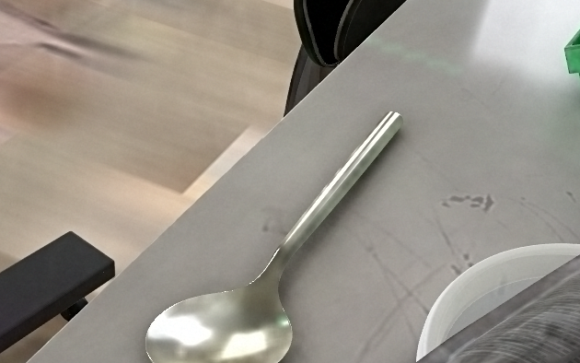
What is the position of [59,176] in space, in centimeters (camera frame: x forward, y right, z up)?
(125.6, -35.3, 0.8)

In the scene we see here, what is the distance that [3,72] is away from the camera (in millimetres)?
1476

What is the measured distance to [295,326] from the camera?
0.770 feet

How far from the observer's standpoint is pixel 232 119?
4.678 ft

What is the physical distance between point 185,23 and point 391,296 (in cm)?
151.1

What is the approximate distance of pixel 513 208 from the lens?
28.9 centimetres

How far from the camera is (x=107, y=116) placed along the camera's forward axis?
54.97 inches

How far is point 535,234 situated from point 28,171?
109.4 cm

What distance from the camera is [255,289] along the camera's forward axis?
0.238 meters

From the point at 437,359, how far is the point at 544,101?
18.0 cm

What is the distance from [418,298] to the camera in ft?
0.815

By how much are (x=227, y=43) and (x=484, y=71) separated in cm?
131.1

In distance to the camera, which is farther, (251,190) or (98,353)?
(251,190)

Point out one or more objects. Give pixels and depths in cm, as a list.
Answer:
- metal spoon [220, 340]: 22.4 cm

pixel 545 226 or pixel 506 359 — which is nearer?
pixel 506 359

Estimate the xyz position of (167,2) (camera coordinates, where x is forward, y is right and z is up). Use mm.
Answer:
(1763, -264, 387)

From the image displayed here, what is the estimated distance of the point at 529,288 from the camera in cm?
23.2
